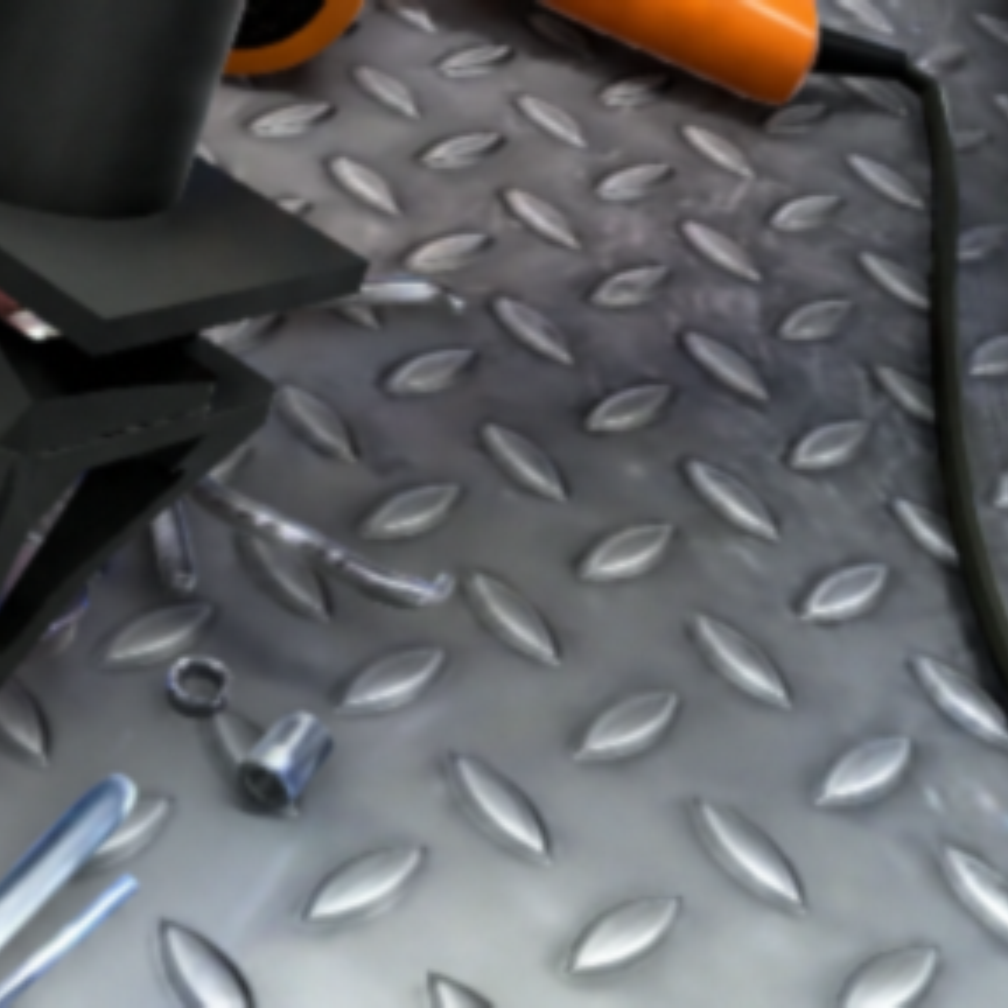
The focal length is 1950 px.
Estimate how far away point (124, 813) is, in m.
0.34
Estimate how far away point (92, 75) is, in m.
0.28
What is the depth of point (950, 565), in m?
0.42
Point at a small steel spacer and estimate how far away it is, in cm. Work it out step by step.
Location: (295, 736)
Opposite edges: (253, 797), (318, 720)
Apparent size = sqrt((318 - 253)^2 + (797 - 720)^2) = 101 px
Real size: about 1.8 cm
Depth = focal length * real size / apparent size = 1950 * 1.8 / 101 = 34.8 cm
